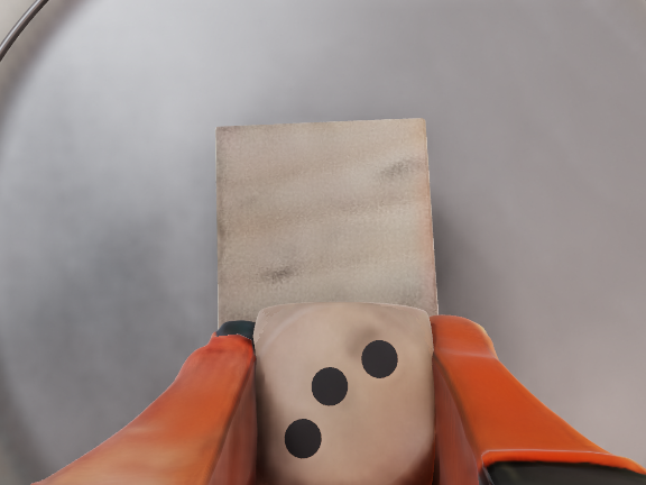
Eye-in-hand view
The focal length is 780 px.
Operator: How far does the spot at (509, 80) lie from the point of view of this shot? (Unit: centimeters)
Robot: It's 23.5 centimetres away.
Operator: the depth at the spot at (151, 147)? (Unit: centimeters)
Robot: The depth is 23.2 centimetres.
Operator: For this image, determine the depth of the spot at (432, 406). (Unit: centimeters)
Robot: Looks like 11.3 centimetres.
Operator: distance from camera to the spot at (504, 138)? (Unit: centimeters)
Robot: I'd estimate 23.1 centimetres.
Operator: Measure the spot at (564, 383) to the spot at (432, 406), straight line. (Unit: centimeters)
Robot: The distance is about 11.8 centimetres.
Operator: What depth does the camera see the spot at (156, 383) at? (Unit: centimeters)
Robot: It's roughly 22.0 centimetres from the lens.
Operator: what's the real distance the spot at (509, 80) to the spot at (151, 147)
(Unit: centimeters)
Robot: They're about 10.9 centimetres apart.
